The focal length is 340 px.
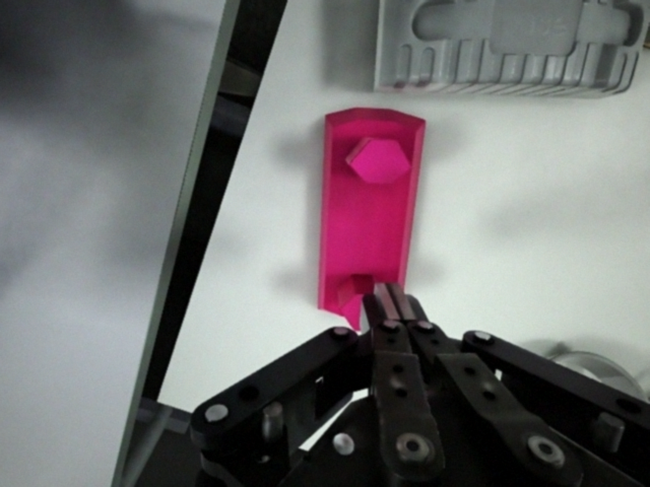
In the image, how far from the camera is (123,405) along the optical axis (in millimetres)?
275

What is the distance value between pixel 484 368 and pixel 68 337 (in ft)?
0.95

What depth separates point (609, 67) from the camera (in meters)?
0.17

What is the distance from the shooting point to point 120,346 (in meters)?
0.26

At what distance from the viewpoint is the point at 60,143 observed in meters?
0.21

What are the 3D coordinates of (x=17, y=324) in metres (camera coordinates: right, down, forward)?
(-0.228, 0.060, 0.252)

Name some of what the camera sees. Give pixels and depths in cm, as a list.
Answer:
- magenta holder (374, 179): 18.8 cm

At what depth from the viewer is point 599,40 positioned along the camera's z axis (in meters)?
0.17

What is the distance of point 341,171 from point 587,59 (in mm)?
137

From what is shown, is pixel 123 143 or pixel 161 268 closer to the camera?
pixel 123 143

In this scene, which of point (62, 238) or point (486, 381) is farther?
point (62, 238)

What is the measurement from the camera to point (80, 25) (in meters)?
0.19

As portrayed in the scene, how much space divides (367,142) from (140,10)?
14.7 centimetres

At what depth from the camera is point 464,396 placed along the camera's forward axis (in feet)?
0.28

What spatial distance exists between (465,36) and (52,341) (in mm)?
339

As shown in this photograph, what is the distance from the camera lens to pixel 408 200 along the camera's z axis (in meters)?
0.23

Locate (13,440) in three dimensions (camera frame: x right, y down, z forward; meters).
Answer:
(-0.263, 0.167, 0.287)

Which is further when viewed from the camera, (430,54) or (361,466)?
(430,54)
